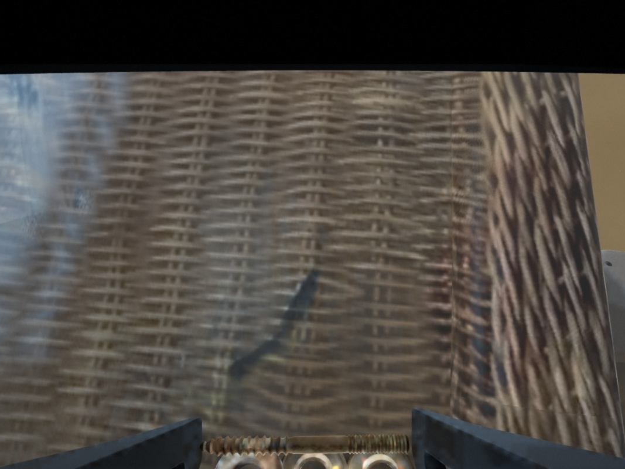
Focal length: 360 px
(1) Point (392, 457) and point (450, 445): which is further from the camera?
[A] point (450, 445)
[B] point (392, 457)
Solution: [B] point (392, 457)
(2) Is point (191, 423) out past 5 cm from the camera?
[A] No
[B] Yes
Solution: [B] Yes
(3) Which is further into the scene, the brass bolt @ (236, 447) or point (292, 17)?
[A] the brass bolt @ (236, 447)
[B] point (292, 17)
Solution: [A] the brass bolt @ (236, 447)
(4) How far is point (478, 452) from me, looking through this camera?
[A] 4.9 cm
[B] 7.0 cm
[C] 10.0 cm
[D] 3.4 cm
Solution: [B] 7.0 cm
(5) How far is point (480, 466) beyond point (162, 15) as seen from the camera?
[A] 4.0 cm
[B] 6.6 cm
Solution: [A] 4.0 cm
